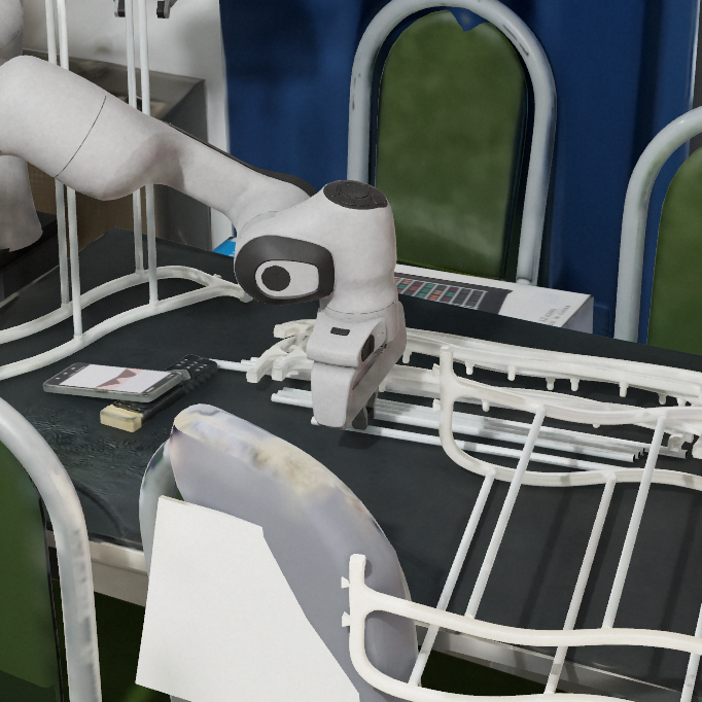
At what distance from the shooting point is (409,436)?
331.0 centimetres

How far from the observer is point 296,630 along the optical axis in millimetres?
2857

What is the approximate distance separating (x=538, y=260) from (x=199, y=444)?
1405 mm

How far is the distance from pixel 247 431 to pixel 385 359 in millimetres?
523

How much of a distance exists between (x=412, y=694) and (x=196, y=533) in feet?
0.878

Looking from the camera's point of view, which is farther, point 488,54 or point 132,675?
point 488,54

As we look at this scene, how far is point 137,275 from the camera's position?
3.717 m

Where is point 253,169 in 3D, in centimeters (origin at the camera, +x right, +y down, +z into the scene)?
(-11.0, -20.5, 328.8)

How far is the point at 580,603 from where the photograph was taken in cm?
294.6

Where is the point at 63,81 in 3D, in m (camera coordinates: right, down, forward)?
(-0.307, -0.287, 3.115)

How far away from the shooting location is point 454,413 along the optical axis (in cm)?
335.9

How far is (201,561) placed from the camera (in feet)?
9.462

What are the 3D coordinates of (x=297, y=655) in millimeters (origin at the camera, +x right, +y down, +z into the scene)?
(-52, 301, 2873)

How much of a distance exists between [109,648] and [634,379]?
0.684m

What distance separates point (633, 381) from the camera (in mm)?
3331

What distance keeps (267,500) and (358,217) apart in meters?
0.478

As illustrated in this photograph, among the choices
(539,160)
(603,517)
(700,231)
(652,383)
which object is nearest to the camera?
(603,517)

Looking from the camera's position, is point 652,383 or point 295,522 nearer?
point 295,522

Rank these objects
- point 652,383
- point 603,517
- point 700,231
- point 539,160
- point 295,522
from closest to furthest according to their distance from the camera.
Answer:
point 295,522, point 603,517, point 652,383, point 700,231, point 539,160

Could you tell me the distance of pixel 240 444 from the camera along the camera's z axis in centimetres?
280.9

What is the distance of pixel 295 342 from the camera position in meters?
3.486

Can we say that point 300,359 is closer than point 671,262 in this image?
Yes

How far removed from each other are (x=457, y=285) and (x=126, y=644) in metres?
0.977
